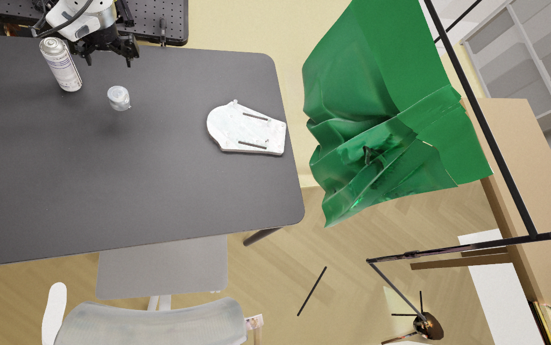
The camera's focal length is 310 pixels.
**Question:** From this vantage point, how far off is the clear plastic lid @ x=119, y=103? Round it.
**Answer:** That's 37 in.

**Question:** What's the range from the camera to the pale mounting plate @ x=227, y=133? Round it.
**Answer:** The depth is 41 in.

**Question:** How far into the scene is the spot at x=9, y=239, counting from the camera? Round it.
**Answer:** I'd say 31 in.

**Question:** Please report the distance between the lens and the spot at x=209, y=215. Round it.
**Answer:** 37 in, roughly.

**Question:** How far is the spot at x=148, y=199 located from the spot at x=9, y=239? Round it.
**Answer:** It comes to 13 in.

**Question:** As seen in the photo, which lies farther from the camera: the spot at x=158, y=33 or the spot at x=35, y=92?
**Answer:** That would be the spot at x=158, y=33.

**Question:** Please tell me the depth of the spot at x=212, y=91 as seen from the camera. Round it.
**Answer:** The camera is 43 in from the spot at x=212, y=91.

